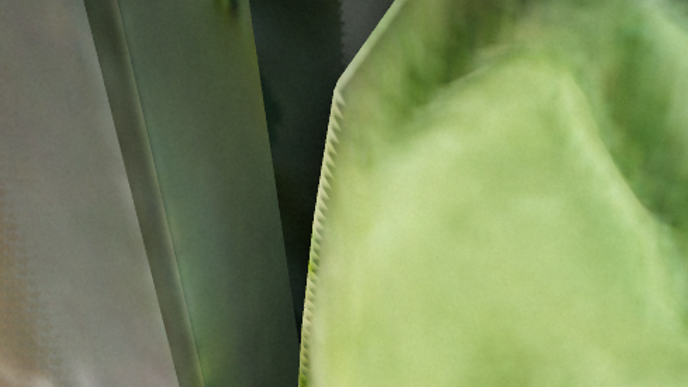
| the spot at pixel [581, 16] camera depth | 0.070 metres |
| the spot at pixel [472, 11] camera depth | 0.073 metres |
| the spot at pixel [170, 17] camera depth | 0.081 metres |
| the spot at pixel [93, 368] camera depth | 0.100 metres |
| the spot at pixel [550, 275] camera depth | 0.083 metres |
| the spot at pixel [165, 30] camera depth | 0.080 metres |
